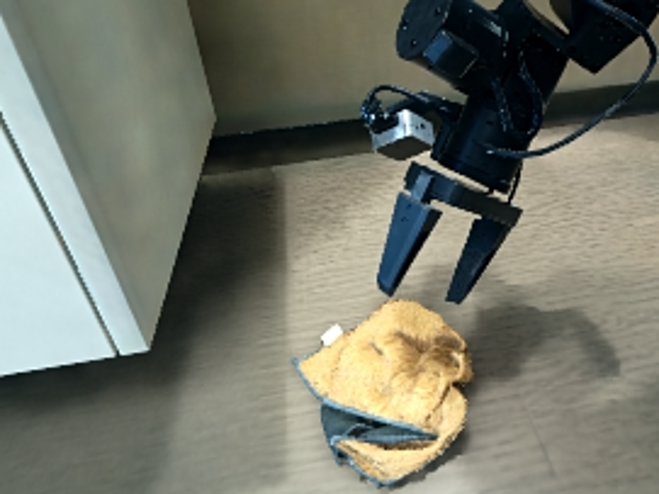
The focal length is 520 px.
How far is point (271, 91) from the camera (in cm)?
68.6
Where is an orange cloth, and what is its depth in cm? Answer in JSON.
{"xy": [395, 375], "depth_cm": 39.5}
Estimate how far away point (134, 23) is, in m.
0.386
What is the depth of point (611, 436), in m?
0.386
